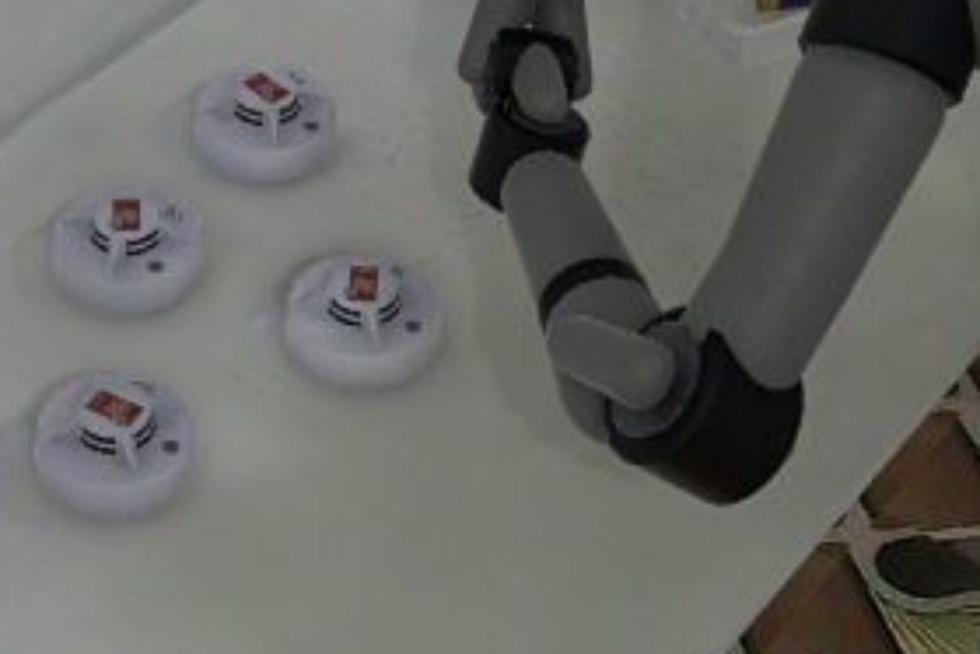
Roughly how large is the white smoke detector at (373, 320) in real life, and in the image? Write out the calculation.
Actual size ≈ 9.2 cm
Edges: (287, 320), (436, 320)
Size in pixels = 436 − 287 = 149 px
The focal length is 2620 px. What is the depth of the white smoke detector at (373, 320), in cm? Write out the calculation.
Distance from the camera = focal length × actual size / size in pixels = 2620 × 9.2 / 149 = 161.8 cm
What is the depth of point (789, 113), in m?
1.333
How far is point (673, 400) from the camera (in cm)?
131.0
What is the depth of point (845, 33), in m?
1.321
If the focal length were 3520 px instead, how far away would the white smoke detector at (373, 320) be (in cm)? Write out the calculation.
Distance from the camera = focal length × actual size / size in pixels = 3520 × 9.2 / 149 = 217.3 cm
